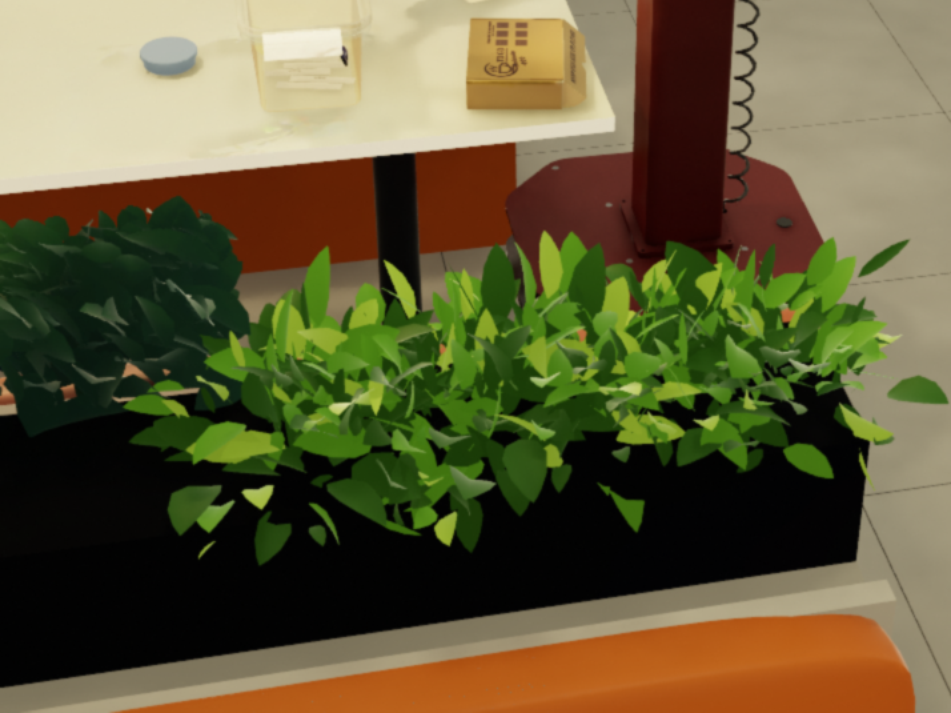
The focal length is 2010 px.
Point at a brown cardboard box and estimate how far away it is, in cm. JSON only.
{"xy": [496, 47], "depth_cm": 312.8}
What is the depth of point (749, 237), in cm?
355.7
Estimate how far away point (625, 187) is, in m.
3.677
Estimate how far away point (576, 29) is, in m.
3.221
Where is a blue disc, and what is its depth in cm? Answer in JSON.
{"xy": [171, 55], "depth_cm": 312.3}
